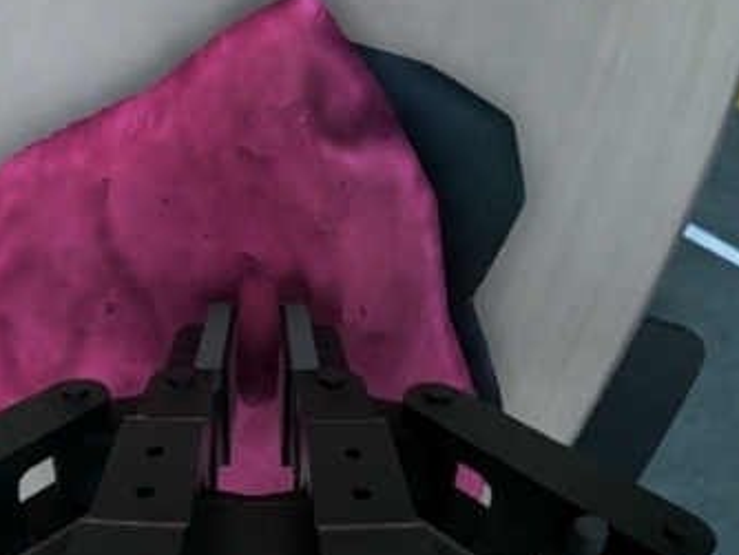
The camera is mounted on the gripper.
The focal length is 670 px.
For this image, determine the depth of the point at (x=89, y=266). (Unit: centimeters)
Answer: 14.9
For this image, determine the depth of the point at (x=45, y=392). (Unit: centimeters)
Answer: 10.3
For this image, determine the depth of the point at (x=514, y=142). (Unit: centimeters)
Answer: 17.6
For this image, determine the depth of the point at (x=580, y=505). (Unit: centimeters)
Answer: 8.7
